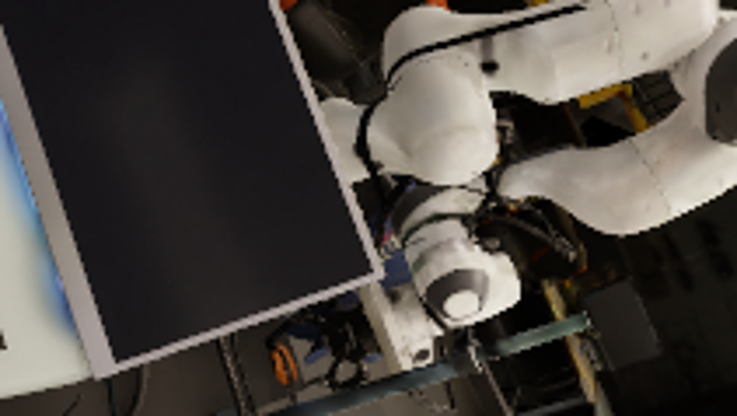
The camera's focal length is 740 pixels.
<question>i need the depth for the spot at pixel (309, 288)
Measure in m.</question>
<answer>0.607</answer>
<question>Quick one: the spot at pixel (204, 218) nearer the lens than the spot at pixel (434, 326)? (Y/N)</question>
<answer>Y.</answer>
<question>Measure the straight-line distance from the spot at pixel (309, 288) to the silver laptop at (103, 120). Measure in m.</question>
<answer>0.222</answer>
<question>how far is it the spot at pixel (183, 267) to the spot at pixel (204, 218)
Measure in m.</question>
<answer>0.045</answer>
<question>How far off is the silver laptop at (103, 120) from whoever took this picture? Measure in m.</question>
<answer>0.598</answer>
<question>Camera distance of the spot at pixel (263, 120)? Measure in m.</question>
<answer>0.635</answer>
